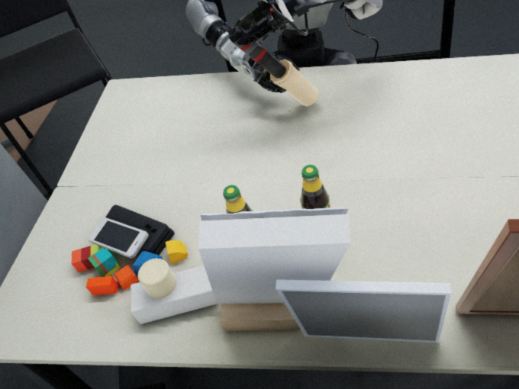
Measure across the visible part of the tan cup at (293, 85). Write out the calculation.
Real span ≈ 5.1 cm
Edge pixels: (288, 93), (302, 75)
Span in pixels = √((302 − 288)² + (93 − 75)²) = 23 px
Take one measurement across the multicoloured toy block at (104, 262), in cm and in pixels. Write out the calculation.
Real span ≈ 4.5 cm
Edge pixels: (96, 251), (110, 270)
Span in pixels = √((110 − 96)² + (270 − 251)²) = 24 px
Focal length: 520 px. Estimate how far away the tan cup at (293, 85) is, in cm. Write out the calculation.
Depth = focal length × real span / span in pixels = 520 × 5.1 / 23 = 115.3 cm
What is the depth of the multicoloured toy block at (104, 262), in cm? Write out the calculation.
Depth = focal length × real span / span in pixels = 520 × 4.5 / 24 = 97.5 cm
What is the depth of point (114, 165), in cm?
122.2
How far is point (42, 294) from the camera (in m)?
1.008
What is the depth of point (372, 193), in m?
1.040
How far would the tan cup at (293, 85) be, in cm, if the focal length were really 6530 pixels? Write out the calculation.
Depth = focal length × real span / span in pixels = 6530 × 5.1 / 23 = 1448.0 cm
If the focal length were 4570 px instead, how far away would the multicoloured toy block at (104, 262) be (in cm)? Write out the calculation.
Depth = focal length × real span / span in pixels = 4570 × 4.5 / 24 = 856.9 cm
